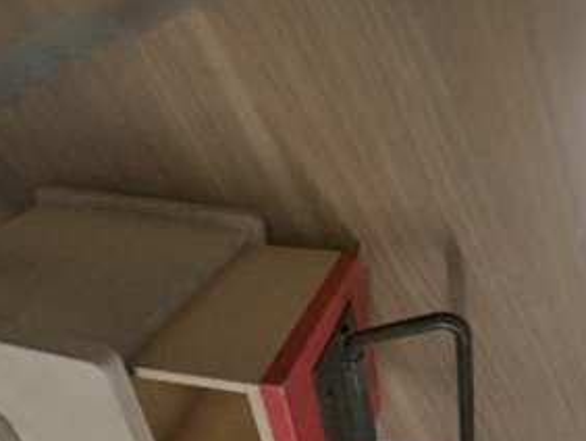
Q1. Measure the straight-line distance from the surface at 462,157 to the wooden box seen at 19,392.
A1. ~0.205m

Q2. Measure the straight-line distance from the surface at 25,315 to the red fronted wooden drawer seen at 291,325.
A2. ~0.112m

Q3. Measure the straight-line distance from the surface at 13,67 to the surface at 555,258.
A3. ~0.299m

Q4. Measure the straight-line distance from the surface at 77,419 to the surface at 287,115.
A4. ~0.152m

Q5. Tell which is farther away: the surface at 167,65 or the red fronted wooden drawer seen at 291,325.
A5. the surface at 167,65

Q6. Relative to the camera, is the surface at 462,157 nearer than the surface at 13,67? (yes/no)
A6. yes

